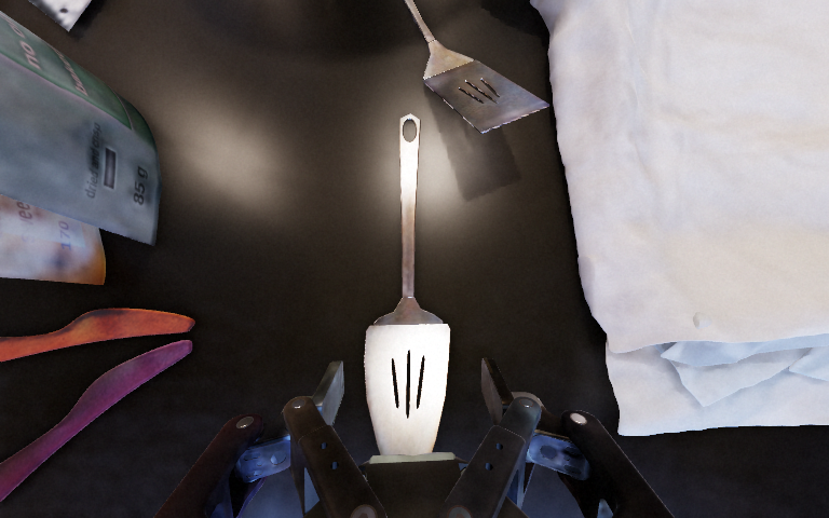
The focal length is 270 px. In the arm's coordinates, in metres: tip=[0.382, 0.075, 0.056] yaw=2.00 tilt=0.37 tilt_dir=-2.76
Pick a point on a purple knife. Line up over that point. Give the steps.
Purple knife: at (110, 385)
Going straight down, the gripper lands at: (413, 359)
Gap right in the image ≈ -0.203 m
Gap up in the image ≈ -0.017 m
Image right, in the arm's axes = (cos(yaw), sin(yaw)) = (cos(2.00), sin(2.00)) = (-0.416, 0.909)
Image up, in the arm's axes = (-sin(yaw), cos(yaw)) = (-0.909, -0.416)
Move = gap right × image right + gap up × image up = -0.203 × (-0.416, 0.909) + (-0.017) × (-0.909, -0.416) = (0.100, -0.177) m
Goal = tip + move = (0.382, 0.075) + (0.100, -0.177) = (0.482, -0.102) m
Distance to move = √(0.100² + (-0.177)²) = 0.203 m
Lined up before moving (within 0.02 m)? 0.203 ≥ 0.02, so no
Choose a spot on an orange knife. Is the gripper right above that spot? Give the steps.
Orange knife: at (108, 324)
Going straight down, the gripper lands at: (413, 359)
Gap right in the image ≈ -0.214 m
Gap up in the image ≈ 0.023 m
Image right, in the arm's axes = (cos(yaw), sin(yaw)) = (cos(2.00), sin(2.00)) = (-0.416, 0.909)
Image up, in the arm's axes = (-sin(yaw), cos(yaw)) = (-0.909, -0.416)
Move = gap right × image right + gap up × image up = -0.214 × (-0.416, 0.909) + 0.023 × (-0.909, -0.416) = (0.068, -0.204) m
Goal = tip + move = (0.382, 0.075) + (0.068, -0.204) = (0.450, -0.129) m
Distance to move = √(0.068² + (-0.204)²) = 0.215 m
Lined up (within 0.02 m)? 0.215 ≥ 0.02, so no
